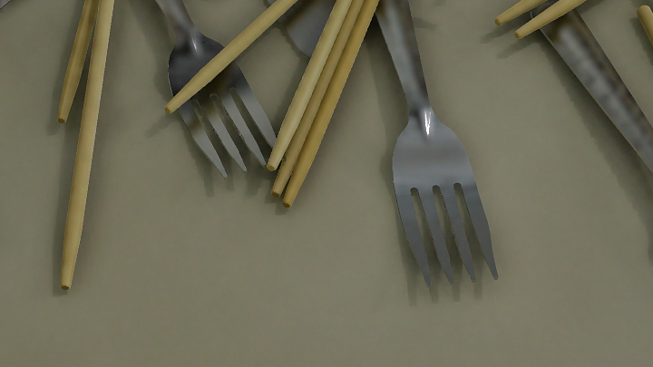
Q1. Work out how far the wooden chopstick at column 314, row 130 is from the camera's viewpoint.
A1. 16.8 inches

Q2. Distance of the point at column 631, row 273 from the lens?
A2. 15.5 inches

Q3. Estimate depth: the silver fork at column 441, row 168.
A3. 16.5 inches

Q4. camera to the point at column 328, row 101 distance pls
A4. 17.1 inches

Q5. For this image, determine the depth of the point at column 404, row 236.
A5. 15.9 inches

Q6. Tell me how far into the scene the point at column 343, row 113 sits, measured from the camera.
A6. 17.3 inches

Q7. How far is the point at column 82, row 141 from me, looking through this camera?
A7. 16.6 inches

